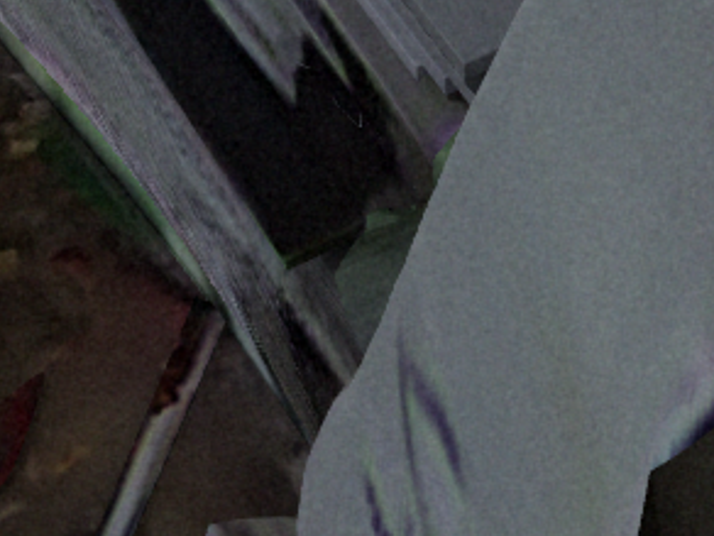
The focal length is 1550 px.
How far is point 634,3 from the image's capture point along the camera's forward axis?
45.4 centimetres

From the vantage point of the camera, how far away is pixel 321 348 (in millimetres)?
924

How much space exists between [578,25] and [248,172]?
39.5 centimetres

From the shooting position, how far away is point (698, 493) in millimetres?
401

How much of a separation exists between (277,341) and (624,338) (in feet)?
1.845

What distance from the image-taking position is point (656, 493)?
1.354 feet

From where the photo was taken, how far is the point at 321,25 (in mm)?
853

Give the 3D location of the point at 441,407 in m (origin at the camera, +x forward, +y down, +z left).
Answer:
(0.553, 0.050, -0.030)

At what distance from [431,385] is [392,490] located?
0.058 m

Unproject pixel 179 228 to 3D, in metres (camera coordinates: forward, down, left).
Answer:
(1.130, -0.029, 0.130)

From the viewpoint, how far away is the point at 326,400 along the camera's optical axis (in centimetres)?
92.5

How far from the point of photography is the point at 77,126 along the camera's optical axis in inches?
50.90

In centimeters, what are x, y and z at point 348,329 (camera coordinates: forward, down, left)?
(84.2, 3.3, 0.5)

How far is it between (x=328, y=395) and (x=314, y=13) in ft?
0.740

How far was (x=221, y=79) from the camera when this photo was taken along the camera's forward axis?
0.915 metres

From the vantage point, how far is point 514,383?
0.507m
